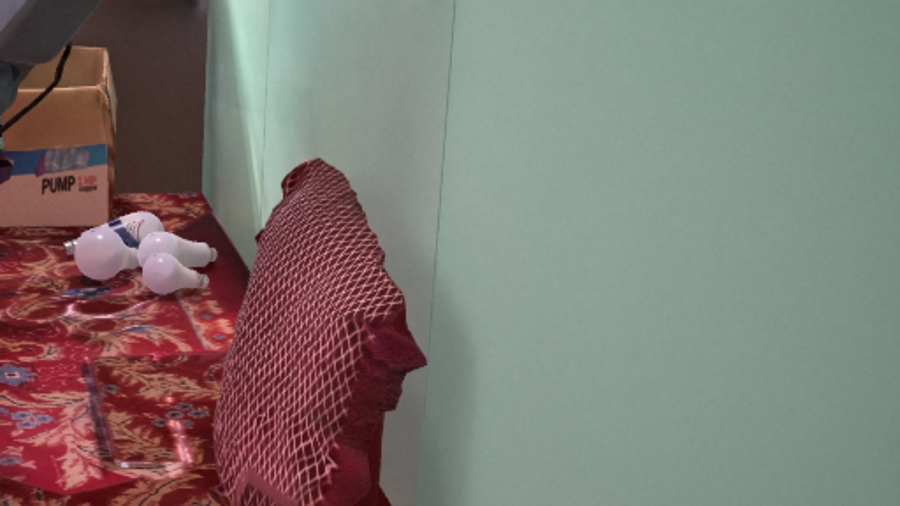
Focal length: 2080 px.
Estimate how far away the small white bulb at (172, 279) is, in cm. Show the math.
Physical span ≈ 5.2 cm
Edges: (164, 294), (181, 265)
Span in the image = sqrt((181 - 164)^2 + (294 - 265)^2) = 34 px
Distance from the camera = focal length * physical span / span in the image = 2080 * 5.2 / 34 = 318.1 cm
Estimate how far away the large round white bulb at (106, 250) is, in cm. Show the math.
Physical span ≈ 8.0 cm
Edges: (75, 263), (124, 244)
Span in the image = sqrt((124 - 75)^2 + (263 - 244)^2) = 53 px
Distance from the camera = focal length * physical span / span in the image = 2080 * 8.0 / 53 = 314.0 cm
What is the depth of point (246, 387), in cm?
238.4
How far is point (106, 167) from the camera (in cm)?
340.5
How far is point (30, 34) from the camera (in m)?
2.269
